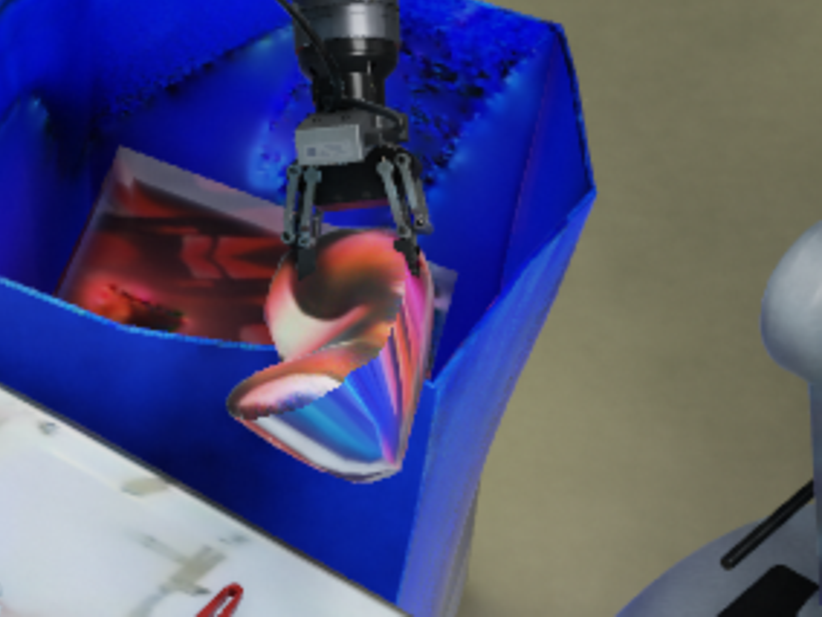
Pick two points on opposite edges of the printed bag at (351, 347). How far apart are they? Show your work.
Actual span: about 12.3 cm
Endpoints: (263, 315), (425, 375)
Span in pixels = sqrt((425 - 263)^2 + (375 - 315)^2) = 173 px
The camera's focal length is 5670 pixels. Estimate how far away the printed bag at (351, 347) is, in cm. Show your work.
Distance = focal length * actual span / span in pixels = 5670 * 12.3 / 173 = 403.1 cm
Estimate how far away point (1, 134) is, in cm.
444.4
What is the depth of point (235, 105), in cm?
457.4
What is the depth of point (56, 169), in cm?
454.9
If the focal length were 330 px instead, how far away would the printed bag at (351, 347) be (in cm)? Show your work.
Distance = focal length * actual span / span in pixels = 330 * 12.3 / 173 = 23.5 cm
